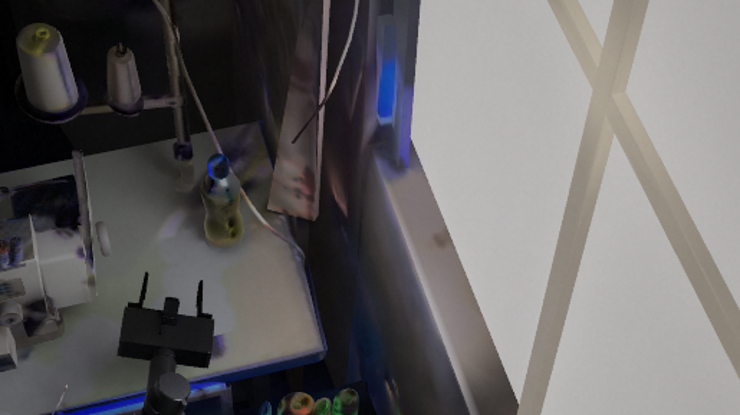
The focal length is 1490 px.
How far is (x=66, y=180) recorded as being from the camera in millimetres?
2746

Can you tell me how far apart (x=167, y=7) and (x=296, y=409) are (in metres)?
0.787

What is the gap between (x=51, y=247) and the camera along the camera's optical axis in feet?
8.801

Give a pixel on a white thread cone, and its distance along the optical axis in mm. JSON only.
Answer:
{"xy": [38, 71], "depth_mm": 2670}

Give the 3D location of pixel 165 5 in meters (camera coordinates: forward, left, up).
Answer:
(2.625, 0.360, 0.358)

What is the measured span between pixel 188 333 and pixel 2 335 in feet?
1.180

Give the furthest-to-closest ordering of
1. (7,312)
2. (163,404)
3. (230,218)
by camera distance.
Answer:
1. (230,218)
2. (7,312)
3. (163,404)

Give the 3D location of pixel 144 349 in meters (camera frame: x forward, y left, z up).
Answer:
(2.648, 0.402, -0.254)

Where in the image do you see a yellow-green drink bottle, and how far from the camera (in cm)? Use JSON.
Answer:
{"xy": [229, 236], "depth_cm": 291.3}

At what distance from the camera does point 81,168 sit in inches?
108.35

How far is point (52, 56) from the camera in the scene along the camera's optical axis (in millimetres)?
2647

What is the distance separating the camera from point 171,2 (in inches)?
103.23

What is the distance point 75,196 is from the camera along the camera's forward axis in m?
2.753

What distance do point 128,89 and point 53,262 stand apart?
34.8 cm

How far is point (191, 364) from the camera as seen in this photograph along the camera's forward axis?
2675 mm

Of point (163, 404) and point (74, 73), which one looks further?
point (74, 73)

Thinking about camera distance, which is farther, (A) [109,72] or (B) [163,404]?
(A) [109,72]

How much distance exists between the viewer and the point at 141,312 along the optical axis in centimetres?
268.9

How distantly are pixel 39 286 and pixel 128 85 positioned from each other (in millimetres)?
403
